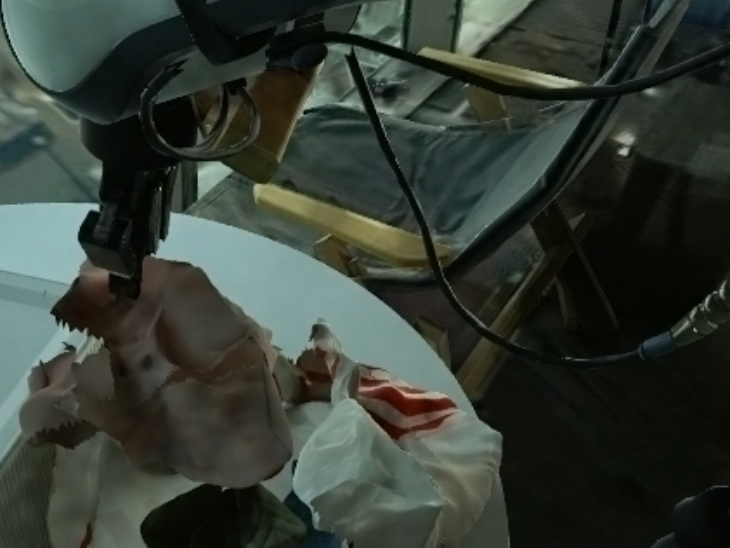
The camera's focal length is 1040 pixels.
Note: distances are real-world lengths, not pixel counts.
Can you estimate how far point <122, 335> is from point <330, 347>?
Point <330, 347> and point <122, 335> are 254 mm apart.
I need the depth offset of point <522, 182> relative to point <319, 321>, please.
Point <522, 182> is more remote from the camera than point <319, 321> by 1109 mm.
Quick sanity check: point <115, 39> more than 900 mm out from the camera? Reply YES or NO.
NO
